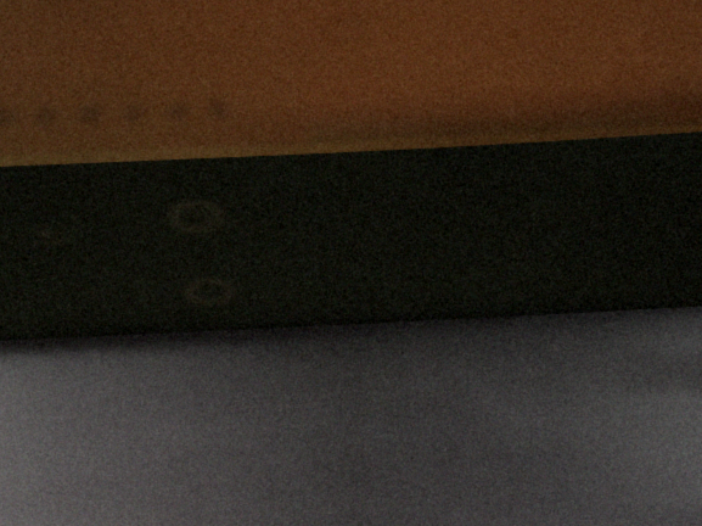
If you stretched a string from point [313, 129] straight to point [274, 239], how long would it be?
Options: 1.0 cm | 2.9 cm | 1.7 cm | 5.0 cm
Answer: 2.9 cm
If you stretched a string from point [183, 251] straight to point [629, 115], how long would it be?
Options: 2.8 cm | 5.1 cm | 1.5 cm | 9.3 cm
Answer: 9.3 cm
If you stretched a string from point [63, 68] straight to point [257, 117], how long would it be?
Options: 17.2 cm | 4.0 cm | 35.5 cm | 8.3 cm
Answer: 4.0 cm
From this vantage point, how far off is point [274, 239]?
Options: 5.7 cm | 2.6 cm | 26.1 cm | 12.2 cm
Answer: 26.1 cm
From the camera's point of view, is point [313, 129] more than 50 cm away?
Options: No | Yes
Answer: No
